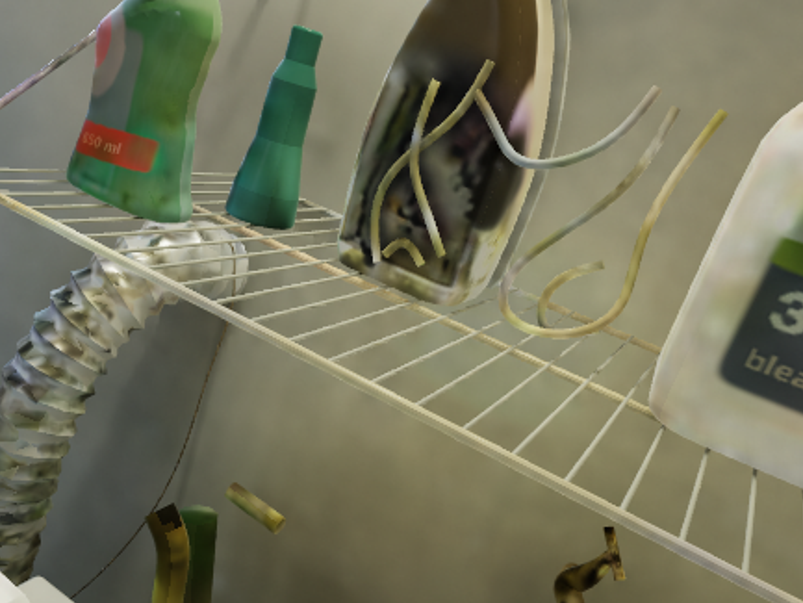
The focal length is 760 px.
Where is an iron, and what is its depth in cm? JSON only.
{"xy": [447, 238], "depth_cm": 51.6}
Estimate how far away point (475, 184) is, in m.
0.501
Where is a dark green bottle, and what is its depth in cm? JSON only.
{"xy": [262, 193], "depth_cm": 58.5}
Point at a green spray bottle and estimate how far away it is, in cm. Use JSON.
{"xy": [147, 141], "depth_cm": 50.8}
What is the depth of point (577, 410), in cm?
65.7
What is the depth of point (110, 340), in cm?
69.8
